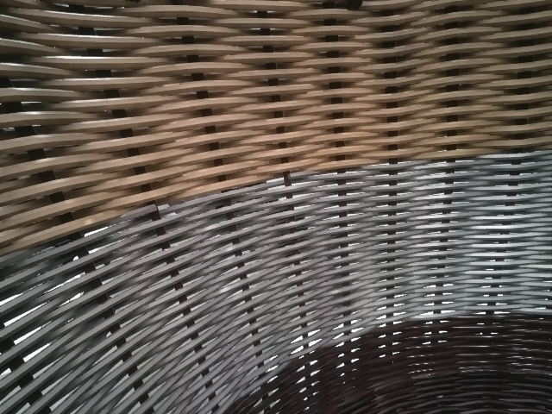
Q1. camera to the clothes basket @ (x=71, y=171) distance pls
Measure in cm. Digits only.
A1. 14.5

Q2. Compute the depth of the point at (x=407, y=159) in camera coordinates. Measure in cm. Digits only.
A2. 23.4

Q3. Range to the point at (x=8, y=131)? Measure in cm. Digits only.
A3. 12.9

Q4. From this vantage point, how far off is the point at (x=278, y=286)? Measure in cm. Digits only.
A4. 21.3

Q5. Tell me by how much the point at (x=319, y=288) is farther from the camera than the point at (x=196, y=168). Measure in cm. Digits only.
A5. 4.7

Q6. Give me the range from the camera to the point at (x=175, y=70). Measure in cm. Digits only.
A6. 16.8

